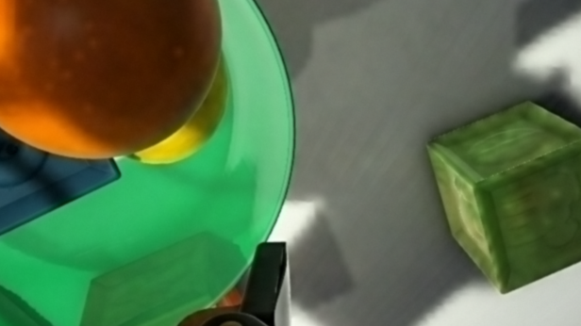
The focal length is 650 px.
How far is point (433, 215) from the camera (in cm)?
31.6
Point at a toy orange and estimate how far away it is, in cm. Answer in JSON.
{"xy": [94, 56], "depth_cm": 14.3}
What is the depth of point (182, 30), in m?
0.154
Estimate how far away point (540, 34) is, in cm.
30.0
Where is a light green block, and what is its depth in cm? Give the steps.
Location: (515, 203)
Edge pixels: (495, 114), (558, 271)
Apparent span = √((558 − 495)² + (271 − 114)²) = 169 px
Actual span ≈ 7.5 cm
Distance from the camera = focal length × actual span / apparent span = 650 × 7.5 / 169 = 28.8 cm
